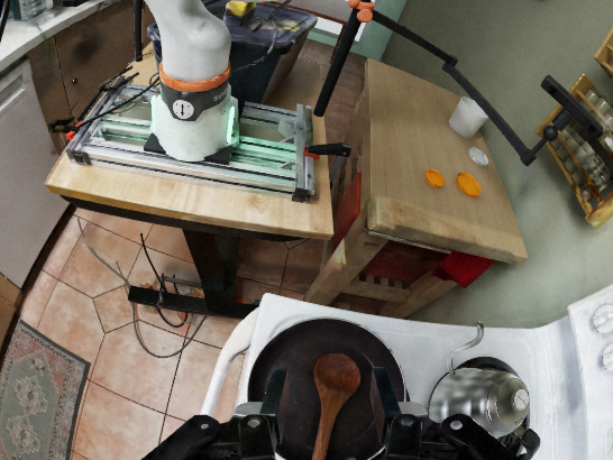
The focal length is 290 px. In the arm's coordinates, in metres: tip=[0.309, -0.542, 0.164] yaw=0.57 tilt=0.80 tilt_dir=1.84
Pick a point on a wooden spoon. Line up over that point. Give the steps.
Wooden spoon: at (338, 388)
Where the gripper would land: (272, 389)
Offset right in the image: about 0.081 m
Offset up in the image: about 0.005 m
Image right, in the arm's axes = (cos(yaw), sin(yaw)) = (cos(0.57), sin(0.57)) = (0.842, 0.540)
Image up, in the arm's axes = (-sin(yaw), cos(yaw)) = (-0.540, 0.842)
Move = offset right * image right + offset up * image up = 0.081 * (0.842, 0.540) + 0.005 * (-0.540, 0.842) = (0.066, 0.048) m
New position = tip + move = (0.309, -0.542) + (0.066, 0.048) = (0.375, -0.494) m
Length of the move = sqrt(0.066^2 + 0.048^2) = 0.082 m
Lined up before moving (within 0.02 m)? 0.082 >= 0.02, so no
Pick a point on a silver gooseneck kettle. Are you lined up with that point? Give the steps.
Silver gooseneck kettle: at (447, 392)
Where the gripper would land: (272, 389)
Offset right in the image: about 0.243 m
Offset up in the image: about -0.016 m
Image right, in the arm's axes = (cos(yaw), sin(yaw)) = (cos(0.57), sin(0.57)) = (0.842, 0.540)
Image up, in the arm's axes = (-sin(yaw), cos(yaw)) = (-0.540, 0.842)
Move = offset right * image right + offset up * image up = 0.243 * (0.842, 0.540) + (-0.016) * (-0.540, 0.842) = (0.213, 0.118) m
New position = tip + move = (0.309, -0.542) + (0.213, 0.118) = (0.522, -0.424) m
Length of the move = sqrt(0.213^2 + 0.118^2) = 0.244 m
Lined up (within 0.02 m)? 0.244 >= 0.02, so no
